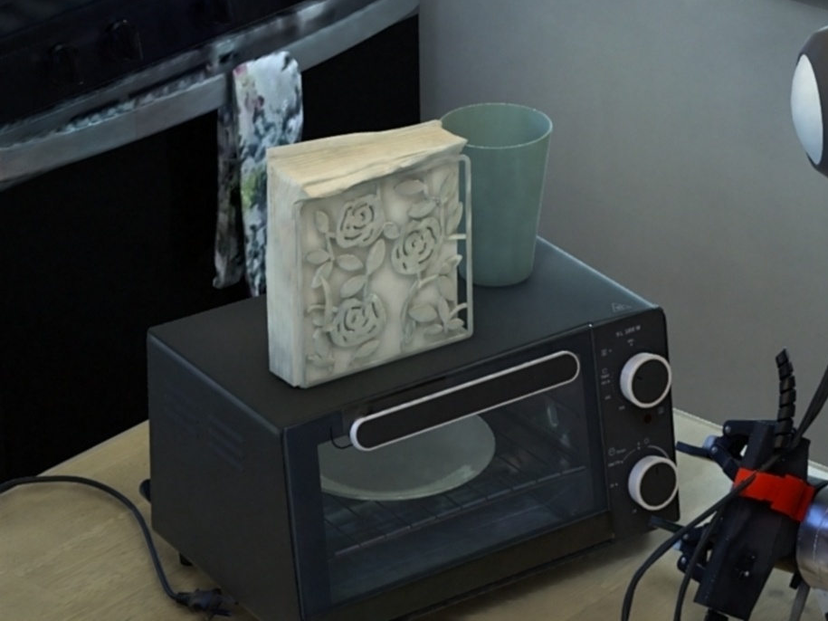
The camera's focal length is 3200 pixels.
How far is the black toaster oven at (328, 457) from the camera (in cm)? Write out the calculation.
Physical span: about 42.8 cm
Opposite edges: (144, 497), (671, 385)
Span in the image = sqrt((671 - 144)^2 + (497 - 385)^2) = 539 px
Distance = focal length * physical span / span in the image = 3200 * 42.8 / 539 = 254.1 cm
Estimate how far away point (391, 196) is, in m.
2.397
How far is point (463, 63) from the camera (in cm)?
426.8
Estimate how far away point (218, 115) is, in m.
3.873
